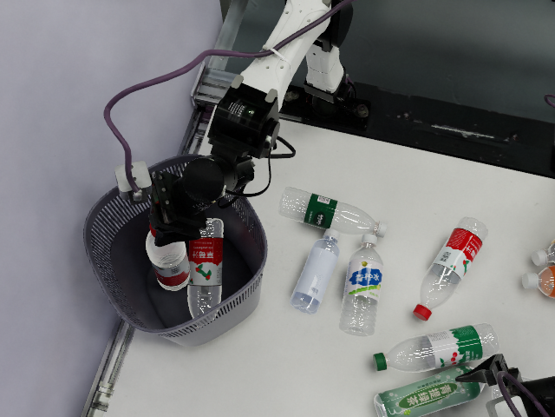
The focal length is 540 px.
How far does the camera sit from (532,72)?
4.159ft

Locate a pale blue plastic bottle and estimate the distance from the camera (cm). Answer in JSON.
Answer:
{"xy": [312, 291], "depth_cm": 101.2}

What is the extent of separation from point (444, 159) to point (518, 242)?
0.23 metres

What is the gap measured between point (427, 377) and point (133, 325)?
1.862ft

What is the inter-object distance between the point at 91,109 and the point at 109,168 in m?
0.14

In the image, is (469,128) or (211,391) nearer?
(211,391)

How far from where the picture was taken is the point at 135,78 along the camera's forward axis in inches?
38.21

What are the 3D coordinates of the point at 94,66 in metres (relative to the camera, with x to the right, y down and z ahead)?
(-0.278, -0.216, 0.815)

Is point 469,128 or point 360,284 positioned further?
point 469,128

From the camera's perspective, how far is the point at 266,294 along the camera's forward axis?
1.07 metres

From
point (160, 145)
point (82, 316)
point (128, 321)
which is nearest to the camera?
point (128, 321)

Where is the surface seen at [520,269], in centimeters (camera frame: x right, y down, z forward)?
(49.2, 12.4, 108.4)

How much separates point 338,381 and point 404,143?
0.53 m

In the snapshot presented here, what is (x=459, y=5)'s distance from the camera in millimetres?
1348

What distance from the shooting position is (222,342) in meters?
1.03

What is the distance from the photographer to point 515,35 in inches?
51.60

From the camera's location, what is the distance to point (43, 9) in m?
0.66

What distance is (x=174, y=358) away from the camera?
3.354ft
